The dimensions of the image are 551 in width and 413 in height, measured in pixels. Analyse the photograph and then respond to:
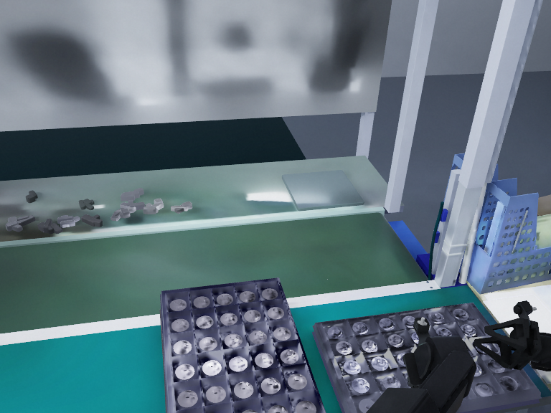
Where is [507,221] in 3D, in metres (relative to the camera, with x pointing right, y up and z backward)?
(0.589, -0.039, -1.370)

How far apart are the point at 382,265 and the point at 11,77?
1.331 m

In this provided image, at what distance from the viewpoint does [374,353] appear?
125.4cm

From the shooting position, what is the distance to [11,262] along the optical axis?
5.087 feet

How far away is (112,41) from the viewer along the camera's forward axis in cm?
177.8

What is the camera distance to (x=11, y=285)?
1.468 m

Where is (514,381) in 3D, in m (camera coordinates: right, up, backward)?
(0.532, -0.390, -1.205)

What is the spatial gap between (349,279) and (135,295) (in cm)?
59.3

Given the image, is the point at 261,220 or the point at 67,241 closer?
the point at 67,241

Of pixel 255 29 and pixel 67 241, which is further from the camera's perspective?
pixel 255 29

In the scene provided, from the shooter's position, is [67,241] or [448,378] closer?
[448,378]

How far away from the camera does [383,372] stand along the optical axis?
1.209 m

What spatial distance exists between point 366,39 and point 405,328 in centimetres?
111.4

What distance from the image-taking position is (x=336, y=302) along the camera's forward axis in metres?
1.447

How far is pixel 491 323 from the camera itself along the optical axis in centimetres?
140.1

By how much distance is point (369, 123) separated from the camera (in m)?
2.168

